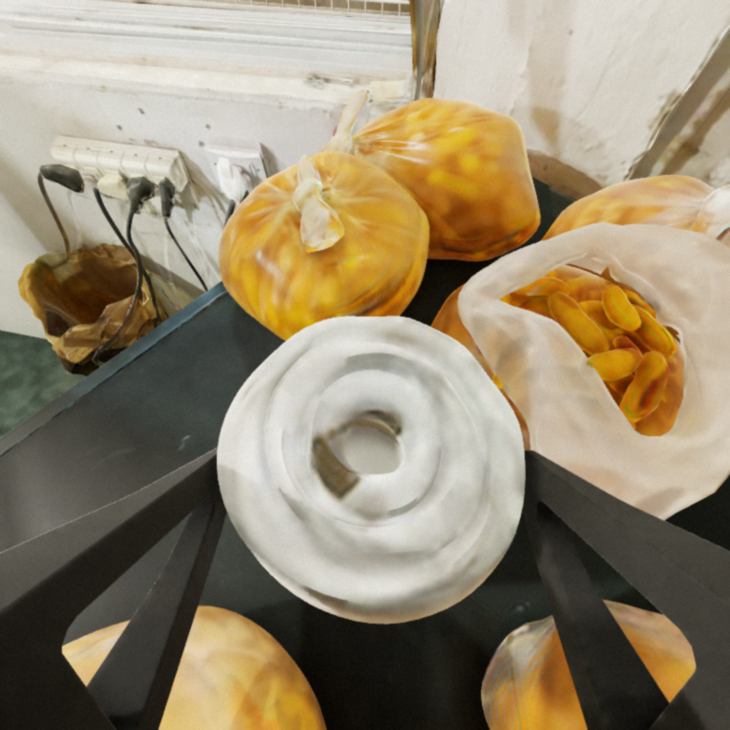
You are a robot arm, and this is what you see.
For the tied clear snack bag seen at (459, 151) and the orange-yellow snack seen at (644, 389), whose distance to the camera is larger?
the tied clear snack bag
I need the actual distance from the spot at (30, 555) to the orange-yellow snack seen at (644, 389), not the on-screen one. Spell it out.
twenty-two centimetres
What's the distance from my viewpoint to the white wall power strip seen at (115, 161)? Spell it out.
sixty-one centimetres
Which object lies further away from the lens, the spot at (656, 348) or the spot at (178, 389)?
the spot at (178, 389)
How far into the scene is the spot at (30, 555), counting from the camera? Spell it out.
six centimetres
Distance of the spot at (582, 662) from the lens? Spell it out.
eight centimetres
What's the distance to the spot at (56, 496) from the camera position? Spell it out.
twenty-six centimetres
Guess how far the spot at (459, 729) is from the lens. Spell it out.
twenty centimetres
